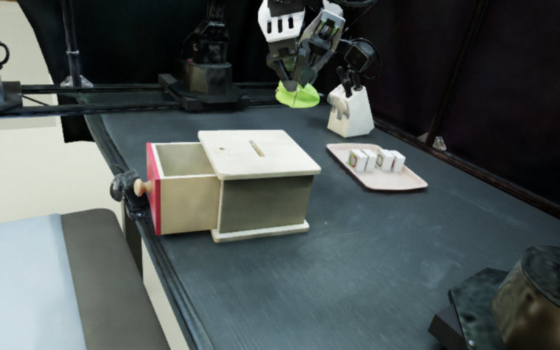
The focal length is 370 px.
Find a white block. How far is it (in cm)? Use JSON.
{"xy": [337, 123], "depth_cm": 97.4}
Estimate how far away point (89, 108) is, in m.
0.863
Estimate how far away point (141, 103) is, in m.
0.928
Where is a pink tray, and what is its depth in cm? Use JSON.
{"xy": [378, 179], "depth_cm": 77.1}
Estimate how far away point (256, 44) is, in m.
1.221
